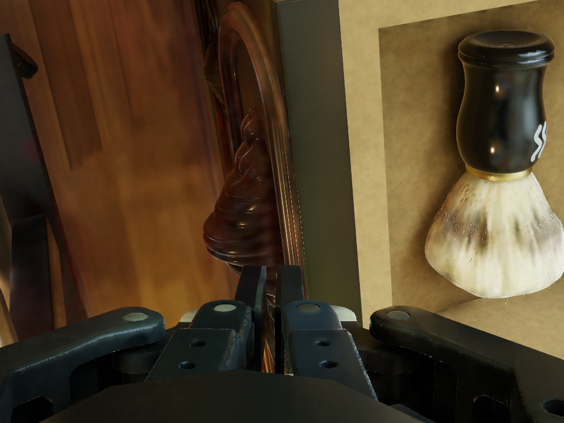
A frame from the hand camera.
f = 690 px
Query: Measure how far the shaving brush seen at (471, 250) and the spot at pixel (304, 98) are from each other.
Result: 4.5in
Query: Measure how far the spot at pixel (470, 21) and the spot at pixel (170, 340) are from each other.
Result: 8.1in
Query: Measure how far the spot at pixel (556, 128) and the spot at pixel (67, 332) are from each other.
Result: 9.8in
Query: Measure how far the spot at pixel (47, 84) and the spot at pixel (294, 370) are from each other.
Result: 42.0in
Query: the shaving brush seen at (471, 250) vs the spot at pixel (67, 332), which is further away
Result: The shaving brush seen at (471, 250)
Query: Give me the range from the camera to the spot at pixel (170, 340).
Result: 4.8in
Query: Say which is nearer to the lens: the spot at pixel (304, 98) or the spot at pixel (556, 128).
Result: The spot at pixel (304, 98)
